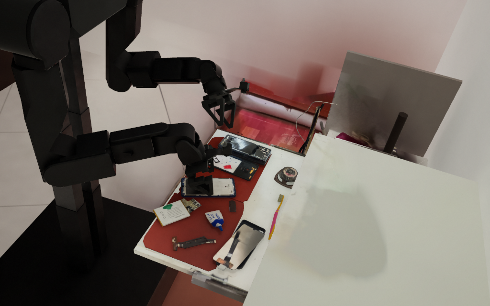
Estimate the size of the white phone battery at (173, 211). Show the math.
Actual span ~ 8.5 cm
Endpoints: (157, 218), (185, 207)
Span in pixels = sqrt((185 - 157)**2 + (218 - 207)**2) = 30 px
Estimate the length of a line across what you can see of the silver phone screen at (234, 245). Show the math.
Actual span ~ 6.6 cm
Endpoints: (228, 239), (246, 256)
Span in pixels = sqrt((246 - 228)**2 + (256 - 239)**2) = 25 px
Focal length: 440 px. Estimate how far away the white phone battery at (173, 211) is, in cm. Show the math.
Depth = focal length * actual span / span in pixels = 440 * 8.5 / 30 = 124.7 cm
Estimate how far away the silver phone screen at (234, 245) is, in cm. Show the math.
Depth = focal length * actual span / span in pixels = 440 * 6.6 / 25 = 116.2 cm
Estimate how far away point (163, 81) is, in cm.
137.6
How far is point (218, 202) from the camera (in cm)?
127.0
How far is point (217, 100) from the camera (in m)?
1.27
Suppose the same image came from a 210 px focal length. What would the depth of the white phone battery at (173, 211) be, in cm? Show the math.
Depth = focal length * actual span / span in pixels = 210 * 8.5 / 30 = 59.5 cm
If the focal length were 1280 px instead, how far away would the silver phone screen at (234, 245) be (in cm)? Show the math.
Depth = focal length * actual span / span in pixels = 1280 * 6.6 / 25 = 337.9 cm
